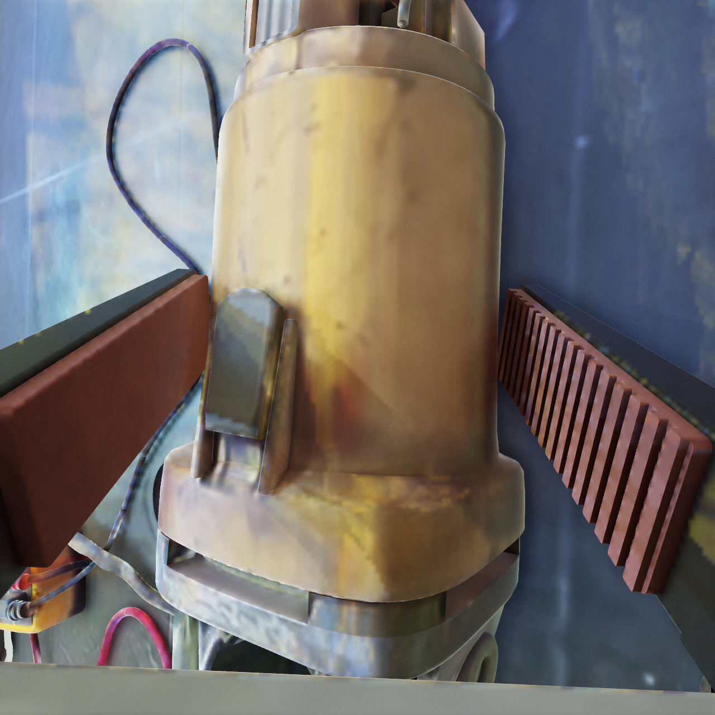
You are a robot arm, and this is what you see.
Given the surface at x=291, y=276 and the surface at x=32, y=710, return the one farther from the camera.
the surface at x=291, y=276

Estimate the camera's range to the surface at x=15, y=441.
52 millimeters

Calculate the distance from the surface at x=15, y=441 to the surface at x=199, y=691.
41 millimeters

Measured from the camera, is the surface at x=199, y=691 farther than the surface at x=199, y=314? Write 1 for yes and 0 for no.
0

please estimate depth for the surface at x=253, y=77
104 millimeters

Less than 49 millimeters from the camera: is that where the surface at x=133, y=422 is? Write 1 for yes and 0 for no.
0

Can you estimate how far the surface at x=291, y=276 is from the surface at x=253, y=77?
46 millimeters

